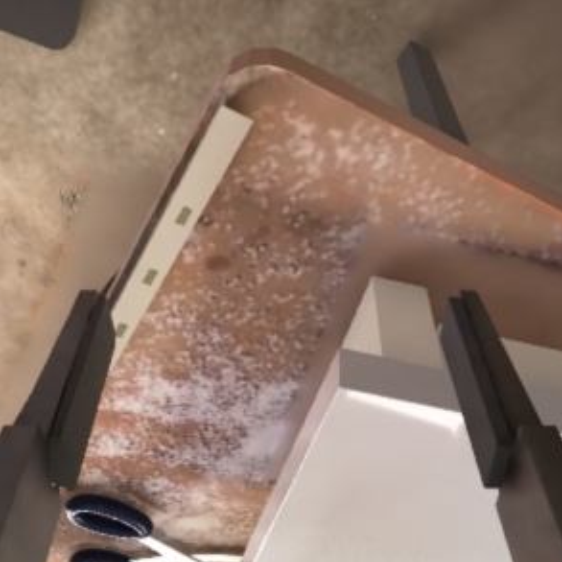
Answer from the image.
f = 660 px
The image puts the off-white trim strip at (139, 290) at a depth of 293mm.
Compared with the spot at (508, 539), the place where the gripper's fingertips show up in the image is higher.
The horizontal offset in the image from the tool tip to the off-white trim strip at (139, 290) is 61mm left.
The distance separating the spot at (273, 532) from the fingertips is 155mm.
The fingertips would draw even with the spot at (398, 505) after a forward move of 31mm.
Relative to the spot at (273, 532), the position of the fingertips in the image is higher.
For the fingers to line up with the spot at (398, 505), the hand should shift 47mm right.
